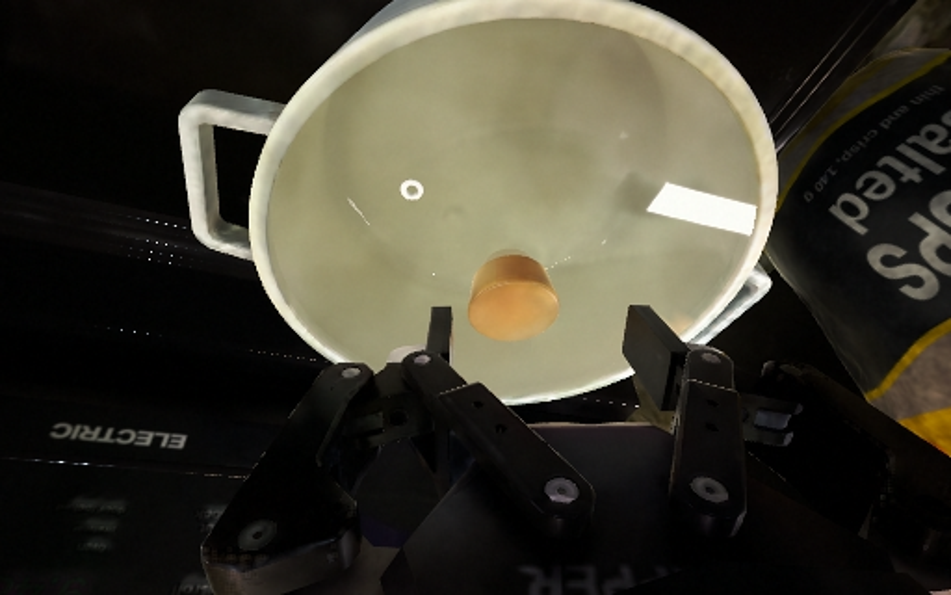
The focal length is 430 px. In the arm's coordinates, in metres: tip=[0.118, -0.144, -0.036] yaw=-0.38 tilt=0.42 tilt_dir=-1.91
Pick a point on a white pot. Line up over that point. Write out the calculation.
White pot: pixel (199, 118)
Going straight down, the gripper lands at: (523, 247)
Gap right in the picture ≈ -0.131 m
Gap up in the picture ≈ 0.054 m
Picture right, in the arm's axes = (cos(yaw), sin(yaw)) = (cos(-0.38), sin(-0.38)) = (0.929, -0.371)
Picture up, in the arm's axes = (-sin(yaw), cos(yaw)) = (0.371, 0.929)
Move = gap right × picture right + gap up × picture up = -0.131 × (0.929, -0.371) + 0.054 × (0.371, 0.929) = (-0.102, 0.099) m
Target = tip + move = (0.118, -0.144) + (-0.102, 0.099) = (0.016, -0.045) m
Length of the move = √((-0.102)² + 0.099²) = 0.142 m
Already lined up (within 0.02 m)? 0.142 ≥ 0.02, so no
